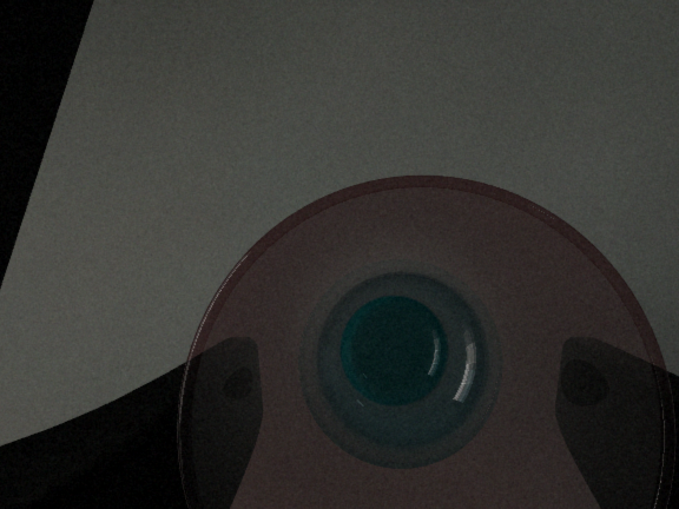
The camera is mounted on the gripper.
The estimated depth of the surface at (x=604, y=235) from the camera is 9.8 inches.
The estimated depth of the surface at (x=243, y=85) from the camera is 11.3 inches.
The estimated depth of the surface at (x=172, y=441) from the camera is 2.5 inches.
